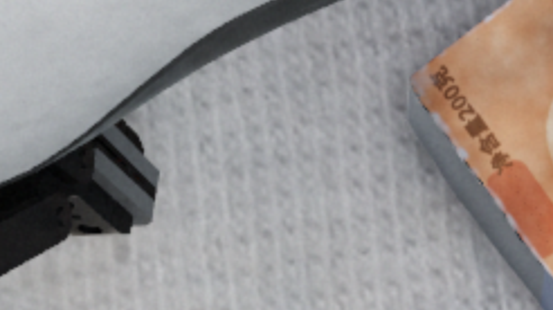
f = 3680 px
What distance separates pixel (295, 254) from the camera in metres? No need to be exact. 1.2 meters
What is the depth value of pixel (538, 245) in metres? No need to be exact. 1.2 meters
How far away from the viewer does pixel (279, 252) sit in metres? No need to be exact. 1.2 meters
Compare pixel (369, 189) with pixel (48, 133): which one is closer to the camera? Pixel (48, 133)
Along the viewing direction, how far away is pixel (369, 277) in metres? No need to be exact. 1.2 meters
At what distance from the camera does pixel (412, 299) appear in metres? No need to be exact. 1.2 meters
